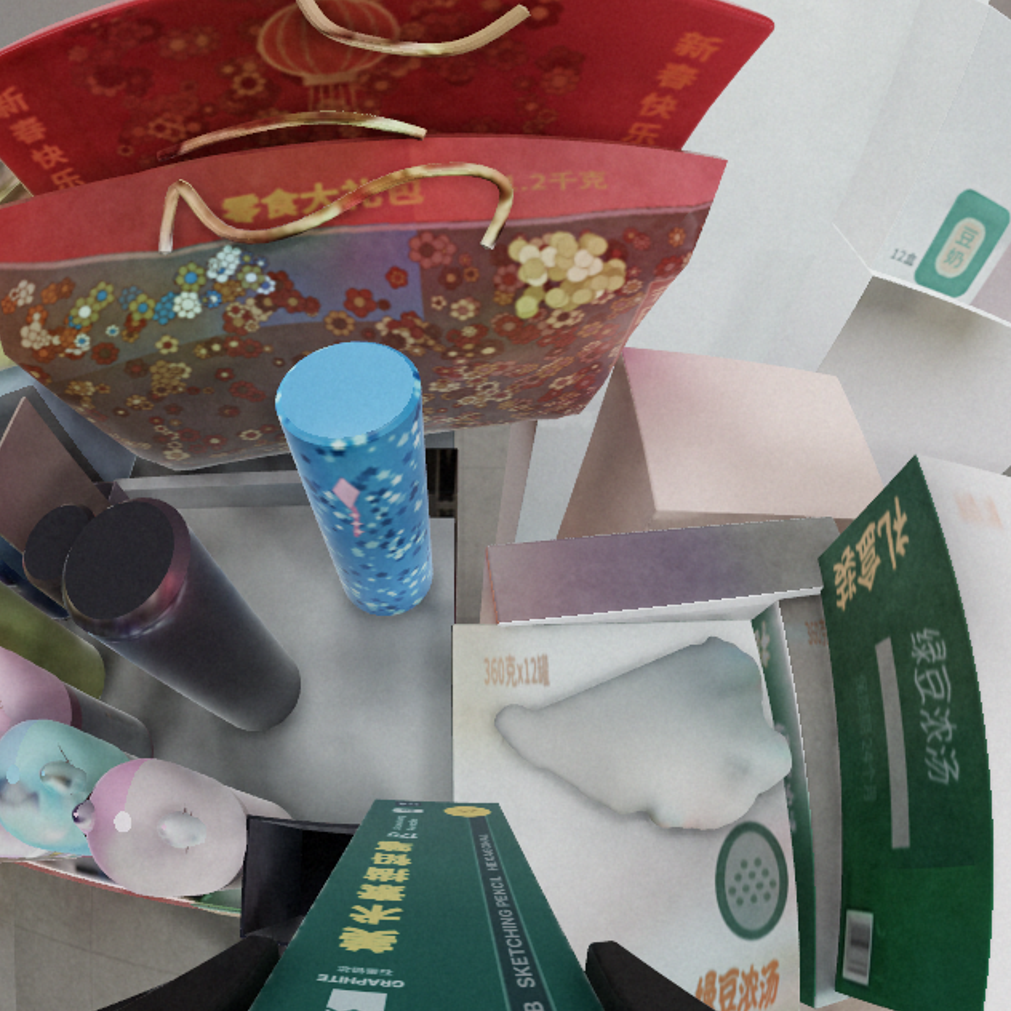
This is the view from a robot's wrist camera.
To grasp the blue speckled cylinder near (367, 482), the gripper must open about 6.2 centimeters.
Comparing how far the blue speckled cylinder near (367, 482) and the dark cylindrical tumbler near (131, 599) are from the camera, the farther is the blue speckled cylinder.
